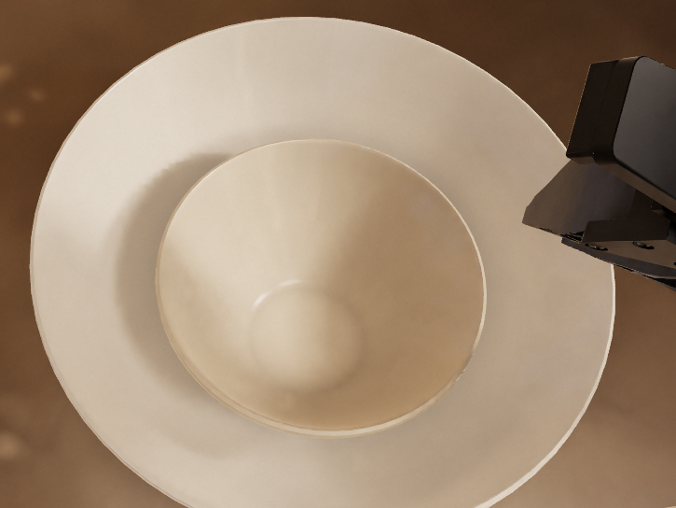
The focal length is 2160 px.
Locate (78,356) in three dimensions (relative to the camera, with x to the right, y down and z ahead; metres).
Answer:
(-0.075, 0.030, 0.630)

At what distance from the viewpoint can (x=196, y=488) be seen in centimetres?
61.6

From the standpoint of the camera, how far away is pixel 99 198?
2.167ft

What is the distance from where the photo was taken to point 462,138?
0.69 metres

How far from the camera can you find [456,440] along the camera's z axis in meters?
0.66

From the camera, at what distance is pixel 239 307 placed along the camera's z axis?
68.2 cm

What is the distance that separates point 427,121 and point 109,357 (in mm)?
128

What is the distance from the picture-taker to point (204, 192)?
26.03 inches

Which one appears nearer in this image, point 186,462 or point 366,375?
point 186,462

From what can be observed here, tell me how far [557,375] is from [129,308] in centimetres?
13.3

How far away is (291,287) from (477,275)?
0.220ft

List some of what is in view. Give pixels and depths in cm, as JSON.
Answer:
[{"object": "small white bowl", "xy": [314, 336], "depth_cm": 68.6}]

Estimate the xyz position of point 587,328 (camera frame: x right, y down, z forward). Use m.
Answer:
(0.075, 0.022, 0.648)

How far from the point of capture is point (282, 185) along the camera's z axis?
67.8 centimetres

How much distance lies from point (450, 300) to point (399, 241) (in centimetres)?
2.8

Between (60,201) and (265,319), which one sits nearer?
(60,201)

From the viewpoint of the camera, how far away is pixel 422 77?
68.5 centimetres
